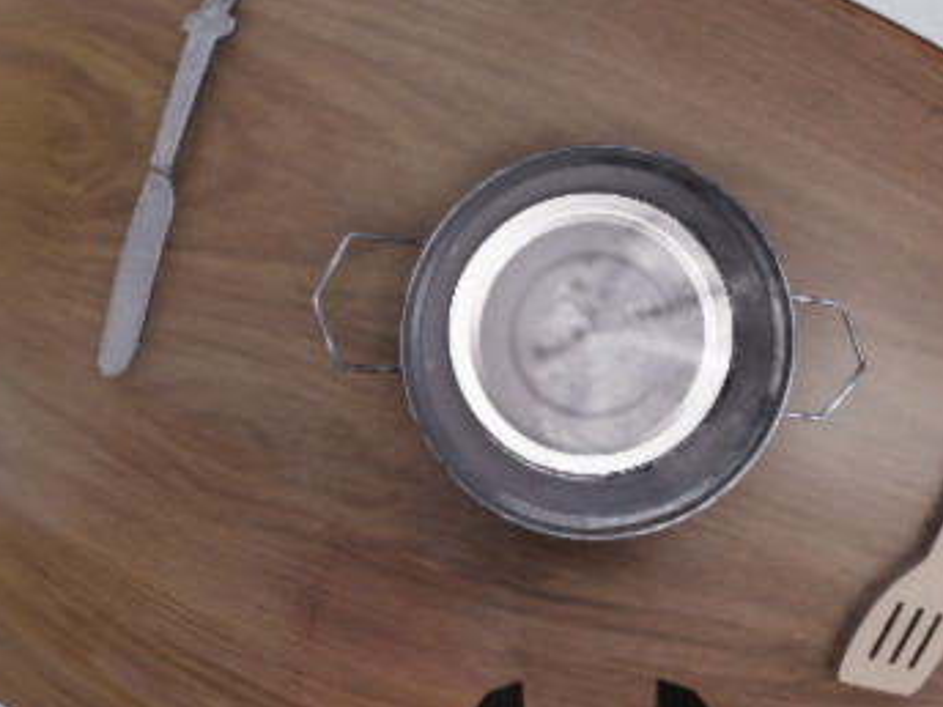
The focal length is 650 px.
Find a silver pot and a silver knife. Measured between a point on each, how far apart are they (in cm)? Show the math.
Silver pot: at (626, 354), depth ≈ 18.6 cm
Silver knife: at (149, 212), depth ≈ 17.5 cm
Offset across the image ≈ 15.6 cm
Depth offset = 18.6 - 17.5 = 1.1 cm
Distance = √(offset across the image² + depth offset²) = √(15.6² + 1.1²) = 15.6 cm
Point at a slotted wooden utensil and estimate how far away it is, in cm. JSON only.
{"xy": [905, 617], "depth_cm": 19.1}
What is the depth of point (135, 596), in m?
0.188
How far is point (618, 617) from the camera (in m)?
0.195
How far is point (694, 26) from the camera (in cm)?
18.0
